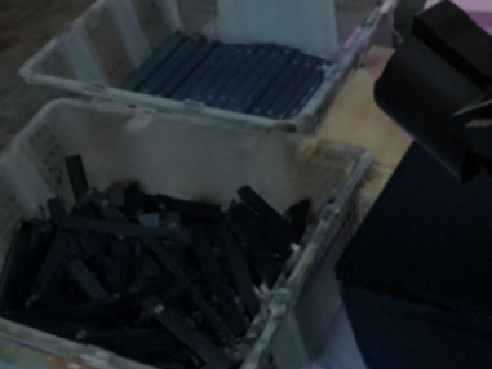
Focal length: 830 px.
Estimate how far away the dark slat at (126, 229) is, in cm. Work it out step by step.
True size ≈ 16.8 cm
Edge pixels: (62, 222), (192, 237)
Apparent size = √((192 − 62)² + (237 − 222)²) = 131 px
Depth = focal length × true size / apparent size = 830 × 16.8 / 131 = 106.4 cm
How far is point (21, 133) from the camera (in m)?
1.097
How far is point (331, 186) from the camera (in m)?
1.011
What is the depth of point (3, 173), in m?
1.066
